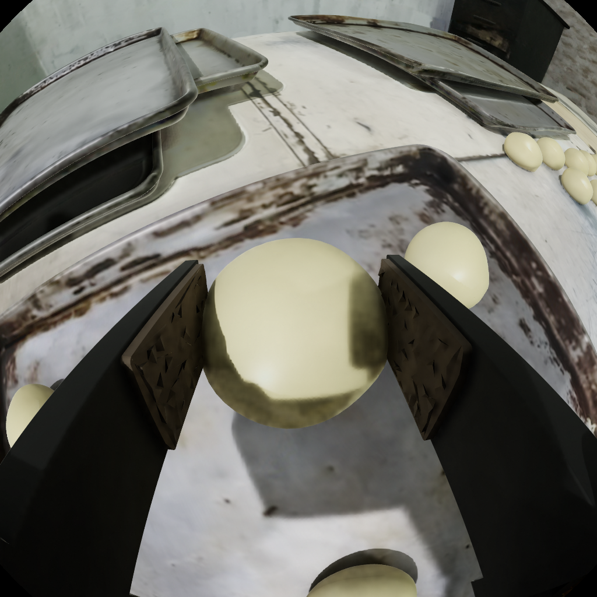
sensor-to-point at (547,123) distance: 344 millimeters
depth of the raw dough ball at (552,161): 251 millimeters
the point at (193,150) behind the point at (64,448) (depth): 216 millimeters
camera range to the point at (206,298): 76 millimeters
the point at (167,230) distance from lens: 164 millimeters
the point at (64,448) to the raw dough ball at (552,161) dist: 523 millimeters
